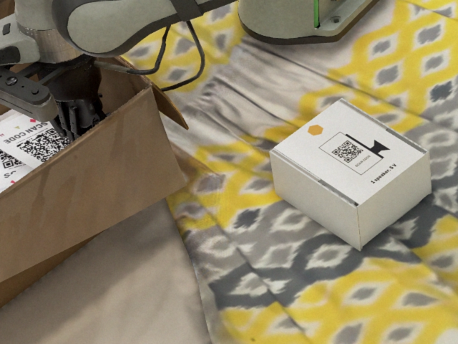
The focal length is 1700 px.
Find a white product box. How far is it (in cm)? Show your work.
Pixel: (355, 162)
Opposite edges: (293, 132), (408, 210)
Apparent size = √((408 - 293)² + (210 - 132)²) = 139 px
Real size ≈ 16.8 cm
Depth = focal length · real size / apparent size = 1700 · 16.8 / 139 = 205.5 cm
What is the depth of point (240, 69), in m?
2.284
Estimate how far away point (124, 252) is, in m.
2.081
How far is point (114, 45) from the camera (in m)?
1.846
